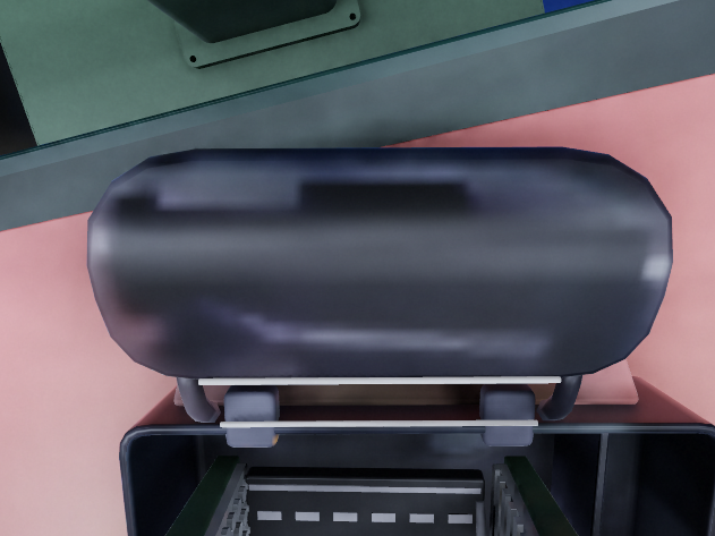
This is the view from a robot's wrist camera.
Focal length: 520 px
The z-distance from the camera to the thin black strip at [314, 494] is 11 cm.
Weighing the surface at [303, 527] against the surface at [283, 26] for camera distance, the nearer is the surface at [303, 527].
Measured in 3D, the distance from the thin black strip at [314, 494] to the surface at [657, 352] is 10 cm.
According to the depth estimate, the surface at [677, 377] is 14 cm from the camera.
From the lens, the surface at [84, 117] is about 54 cm away.
